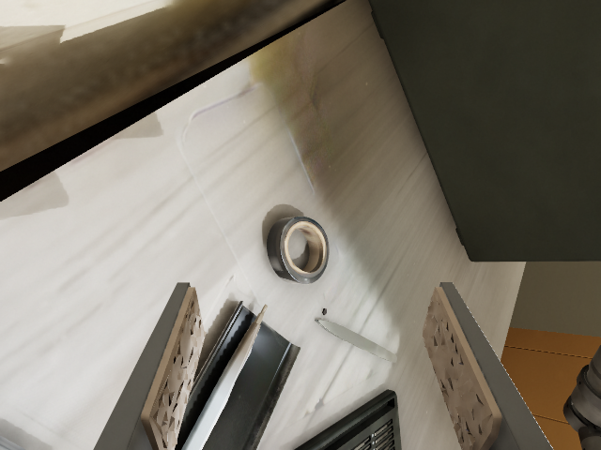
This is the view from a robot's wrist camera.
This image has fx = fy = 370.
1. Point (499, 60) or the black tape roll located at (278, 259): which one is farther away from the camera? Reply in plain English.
Comparing the black tape roll located at (278, 259) and point (499, 60), the more distant object is point (499, 60).
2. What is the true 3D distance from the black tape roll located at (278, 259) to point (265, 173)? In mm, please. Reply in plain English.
The straight-line distance between the black tape roll located at (278, 259) and point (265, 173) is 64 mm.
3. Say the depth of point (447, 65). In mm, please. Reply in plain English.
The distance between the lens and point (447, 65) is 372 mm.
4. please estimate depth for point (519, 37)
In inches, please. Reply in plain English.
Point (519, 37) lies at roughly 12.8 in from the camera.
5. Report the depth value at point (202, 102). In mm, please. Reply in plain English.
Looking through the camera, point (202, 102) is about 239 mm away.
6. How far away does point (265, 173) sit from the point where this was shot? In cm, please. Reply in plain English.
Point (265, 173) appears at a camera distance of 27.2 cm.
